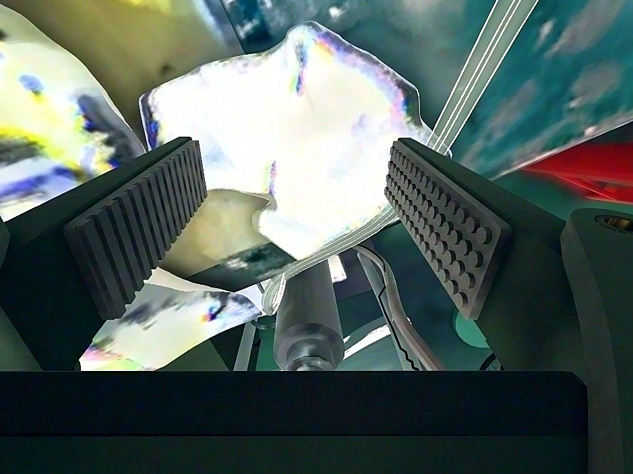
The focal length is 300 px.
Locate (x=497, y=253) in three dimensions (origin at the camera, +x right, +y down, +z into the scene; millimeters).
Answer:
(32, 3, 54)

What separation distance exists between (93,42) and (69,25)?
0.014 metres

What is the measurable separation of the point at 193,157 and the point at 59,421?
9.3 centimetres

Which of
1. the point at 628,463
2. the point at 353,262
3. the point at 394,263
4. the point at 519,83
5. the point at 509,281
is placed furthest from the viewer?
the point at 394,263

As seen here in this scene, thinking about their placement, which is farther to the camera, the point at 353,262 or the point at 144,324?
the point at 353,262

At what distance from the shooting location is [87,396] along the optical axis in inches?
0.90

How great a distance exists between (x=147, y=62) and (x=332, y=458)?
21.0 centimetres

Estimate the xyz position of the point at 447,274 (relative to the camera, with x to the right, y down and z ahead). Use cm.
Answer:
(2.9, 0.8, 6.9)

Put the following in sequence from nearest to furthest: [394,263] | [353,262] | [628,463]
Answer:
[628,463] < [353,262] < [394,263]

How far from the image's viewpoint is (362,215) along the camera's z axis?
7.67 inches

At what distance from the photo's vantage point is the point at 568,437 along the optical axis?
2.2cm

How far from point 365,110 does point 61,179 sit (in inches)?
6.11

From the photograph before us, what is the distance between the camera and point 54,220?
0.047 meters

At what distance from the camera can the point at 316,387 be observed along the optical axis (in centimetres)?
2.5

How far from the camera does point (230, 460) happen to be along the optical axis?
0.77 inches

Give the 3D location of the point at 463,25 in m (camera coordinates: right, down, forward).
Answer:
(0.082, -0.120, 0.170)

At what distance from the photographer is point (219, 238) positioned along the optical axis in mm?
209

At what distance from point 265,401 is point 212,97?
17.0cm

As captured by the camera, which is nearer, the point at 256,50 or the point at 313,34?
the point at 313,34

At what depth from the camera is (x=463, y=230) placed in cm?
6.3

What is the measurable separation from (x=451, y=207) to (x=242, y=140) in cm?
13.6

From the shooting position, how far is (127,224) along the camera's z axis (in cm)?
6.2

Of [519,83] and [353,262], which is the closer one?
[519,83]
